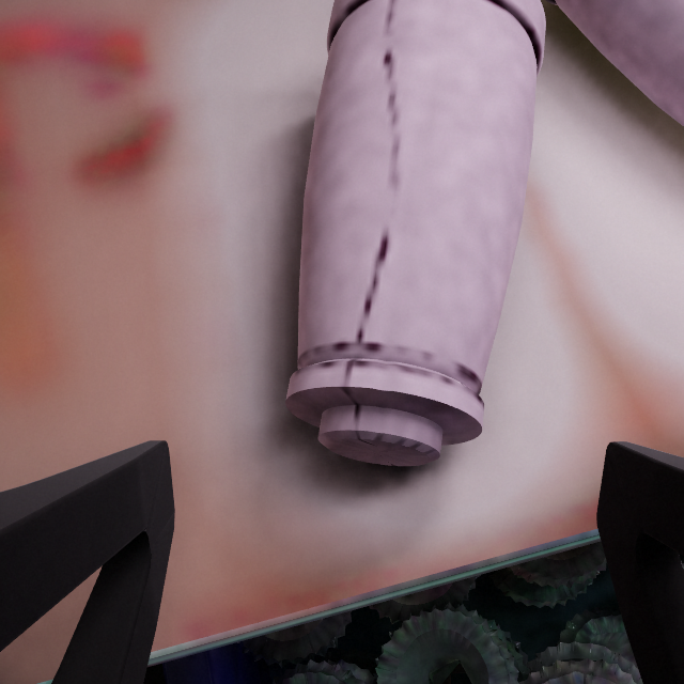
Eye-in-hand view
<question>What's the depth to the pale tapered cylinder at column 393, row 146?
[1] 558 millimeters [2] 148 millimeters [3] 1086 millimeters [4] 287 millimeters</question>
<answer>2</answer>
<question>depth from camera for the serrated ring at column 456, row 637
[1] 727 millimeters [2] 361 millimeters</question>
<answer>2</answer>
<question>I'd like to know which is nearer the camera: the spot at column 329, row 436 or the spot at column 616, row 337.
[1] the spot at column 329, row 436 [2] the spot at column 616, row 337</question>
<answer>1</answer>
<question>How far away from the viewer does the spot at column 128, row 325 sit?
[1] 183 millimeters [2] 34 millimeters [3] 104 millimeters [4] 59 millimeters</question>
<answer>1</answer>
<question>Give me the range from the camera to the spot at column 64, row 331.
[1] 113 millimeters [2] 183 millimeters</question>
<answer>2</answer>
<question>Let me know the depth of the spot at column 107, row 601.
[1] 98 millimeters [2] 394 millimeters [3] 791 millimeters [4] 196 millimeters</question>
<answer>1</answer>
